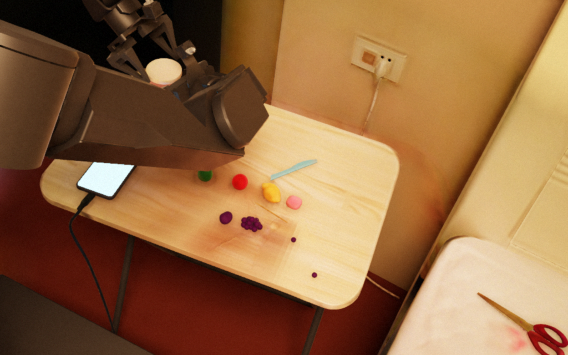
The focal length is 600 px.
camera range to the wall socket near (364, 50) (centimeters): 129
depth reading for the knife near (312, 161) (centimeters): 116
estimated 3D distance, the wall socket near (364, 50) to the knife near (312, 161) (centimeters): 30
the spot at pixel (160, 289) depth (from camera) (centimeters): 170
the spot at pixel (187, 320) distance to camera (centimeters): 165
